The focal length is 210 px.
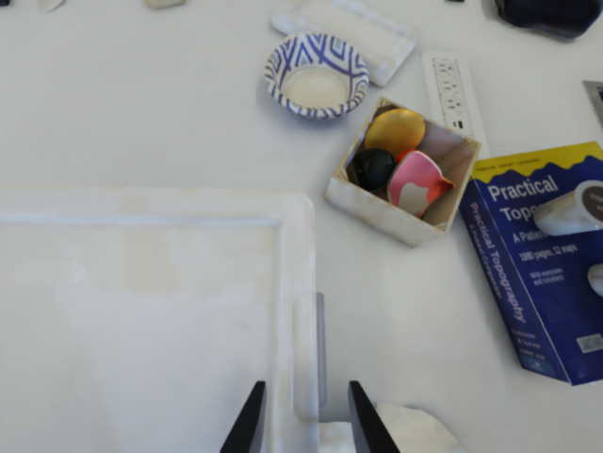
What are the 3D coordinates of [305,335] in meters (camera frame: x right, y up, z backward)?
(0.002, -0.064, -0.124)

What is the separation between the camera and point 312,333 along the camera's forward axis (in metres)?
0.12

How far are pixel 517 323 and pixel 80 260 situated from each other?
0.40m

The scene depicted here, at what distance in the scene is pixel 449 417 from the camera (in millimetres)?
223

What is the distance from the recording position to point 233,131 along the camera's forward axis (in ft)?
1.02

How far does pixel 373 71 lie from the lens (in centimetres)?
32.9

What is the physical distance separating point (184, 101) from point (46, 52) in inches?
9.68

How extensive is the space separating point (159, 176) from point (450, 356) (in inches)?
16.66

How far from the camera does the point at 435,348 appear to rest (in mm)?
241

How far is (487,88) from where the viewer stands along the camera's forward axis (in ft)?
1.16

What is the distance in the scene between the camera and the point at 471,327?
0.816 ft

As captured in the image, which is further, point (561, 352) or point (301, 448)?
point (561, 352)

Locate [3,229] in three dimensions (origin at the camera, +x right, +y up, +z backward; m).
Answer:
(-0.195, -0.002, -0.138)

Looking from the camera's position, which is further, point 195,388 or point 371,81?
point 371,81

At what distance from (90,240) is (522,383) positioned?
0.43 meters

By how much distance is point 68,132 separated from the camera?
0.982ft

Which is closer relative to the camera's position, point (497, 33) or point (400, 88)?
point (400, 88)
